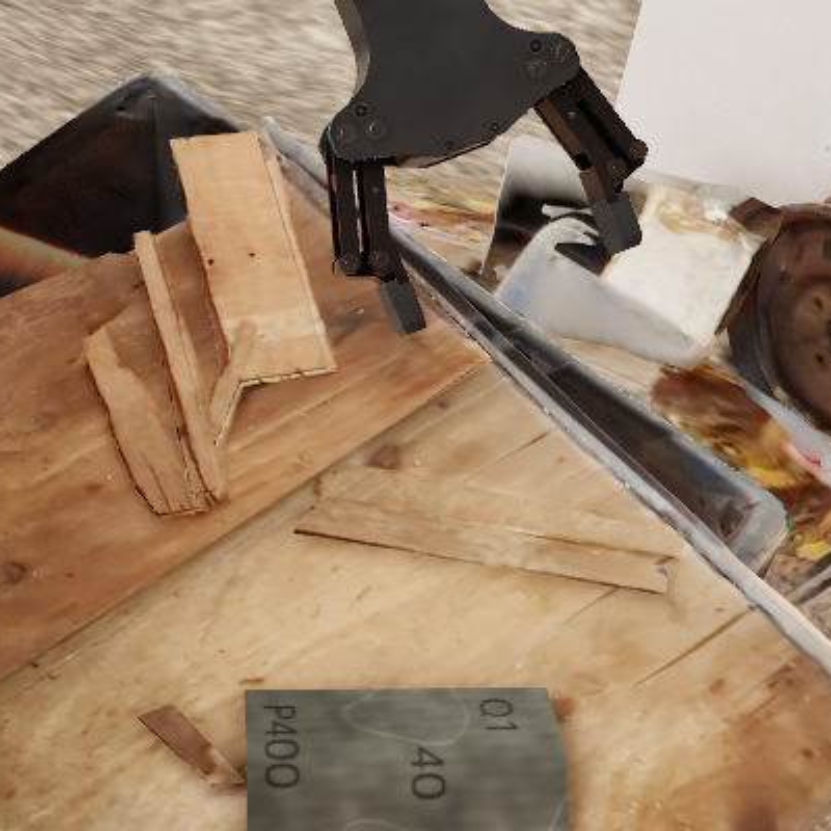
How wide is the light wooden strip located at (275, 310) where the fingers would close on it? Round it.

approximately 0.04m

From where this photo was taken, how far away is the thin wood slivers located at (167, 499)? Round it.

approximately 0.70m

